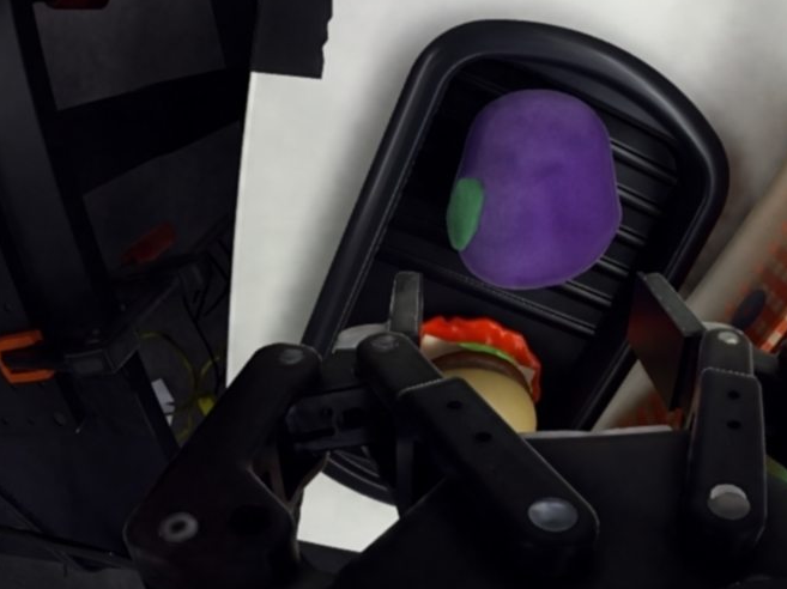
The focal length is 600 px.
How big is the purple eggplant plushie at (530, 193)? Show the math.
Real size: about 7.5 cm
Edge pixels: (514, 92), (545, 285)
Apparent size = sqrt((545 - 514)^2 + (285 - 92)^2) = 195 px
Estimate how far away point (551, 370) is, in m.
0.304
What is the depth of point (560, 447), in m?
0.091
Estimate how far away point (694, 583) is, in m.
0.061
